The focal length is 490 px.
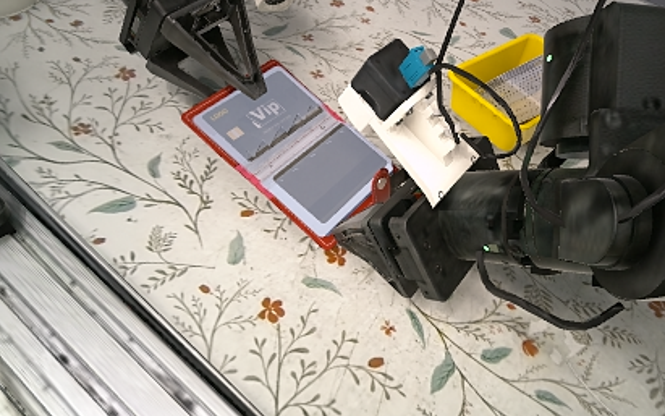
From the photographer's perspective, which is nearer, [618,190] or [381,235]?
[618,190]

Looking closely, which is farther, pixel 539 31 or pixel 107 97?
pixel 539 31

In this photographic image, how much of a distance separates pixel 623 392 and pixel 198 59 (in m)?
0.378

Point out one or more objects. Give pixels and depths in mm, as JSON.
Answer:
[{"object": "red card holder", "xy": [332, 178], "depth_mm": 390}]

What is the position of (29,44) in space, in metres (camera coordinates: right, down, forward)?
(-0.288, -0.156, 0.507)

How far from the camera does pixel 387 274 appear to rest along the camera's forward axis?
13.05 inches

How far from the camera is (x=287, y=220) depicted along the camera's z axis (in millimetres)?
389

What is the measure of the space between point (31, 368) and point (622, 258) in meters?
0.331

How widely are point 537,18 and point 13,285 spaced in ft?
1.983

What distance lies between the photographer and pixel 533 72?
17.64 inches

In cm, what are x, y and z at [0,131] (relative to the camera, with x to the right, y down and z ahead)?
(-27.1, -6.2, 43.4)

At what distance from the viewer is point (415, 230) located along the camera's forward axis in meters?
0.279

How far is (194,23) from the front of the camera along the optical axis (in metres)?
0.354

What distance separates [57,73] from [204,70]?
0.130 meters

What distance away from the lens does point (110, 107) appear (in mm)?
459

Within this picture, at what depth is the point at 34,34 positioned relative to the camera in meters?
0.517

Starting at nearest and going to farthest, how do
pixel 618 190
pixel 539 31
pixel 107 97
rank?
pixel 618 190 < pixel 107 97 < pixel 539 31

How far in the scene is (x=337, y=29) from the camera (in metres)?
0.555
